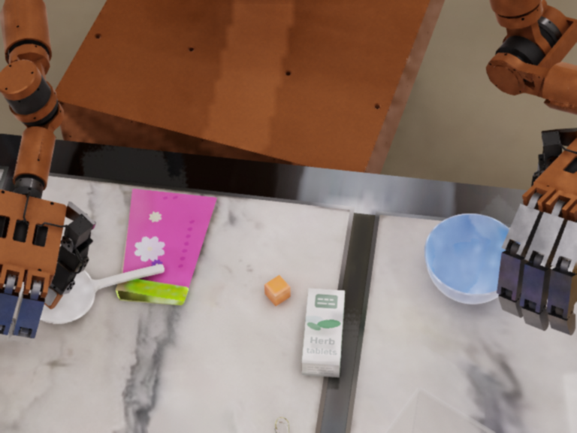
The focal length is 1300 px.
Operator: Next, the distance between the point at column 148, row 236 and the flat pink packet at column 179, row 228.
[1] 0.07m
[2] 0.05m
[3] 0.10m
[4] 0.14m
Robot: [2]
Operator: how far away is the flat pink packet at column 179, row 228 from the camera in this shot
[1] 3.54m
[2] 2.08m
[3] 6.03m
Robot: [2]
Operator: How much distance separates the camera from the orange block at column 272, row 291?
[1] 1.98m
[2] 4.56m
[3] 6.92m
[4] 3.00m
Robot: [1]
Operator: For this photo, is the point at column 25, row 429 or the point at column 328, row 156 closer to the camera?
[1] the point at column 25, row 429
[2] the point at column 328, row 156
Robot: [1]
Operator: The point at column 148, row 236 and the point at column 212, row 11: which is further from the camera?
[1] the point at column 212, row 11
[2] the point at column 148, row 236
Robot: [1]
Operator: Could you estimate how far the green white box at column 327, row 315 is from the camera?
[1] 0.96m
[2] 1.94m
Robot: [2]
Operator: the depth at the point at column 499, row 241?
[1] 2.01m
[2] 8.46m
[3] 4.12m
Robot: [1]
